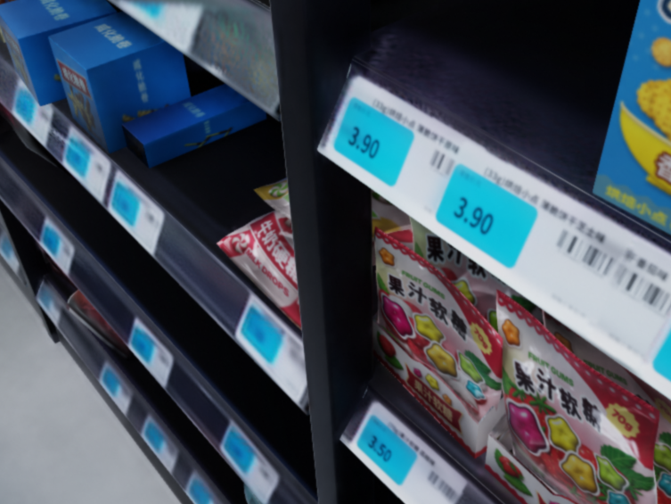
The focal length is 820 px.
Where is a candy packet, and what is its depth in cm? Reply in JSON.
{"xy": [456, 352], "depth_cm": 43.5}
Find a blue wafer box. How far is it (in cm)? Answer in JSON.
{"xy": [97, 76], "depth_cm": 66.4}
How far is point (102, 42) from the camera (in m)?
0.686
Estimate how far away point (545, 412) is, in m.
0.396
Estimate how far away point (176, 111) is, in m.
0.712
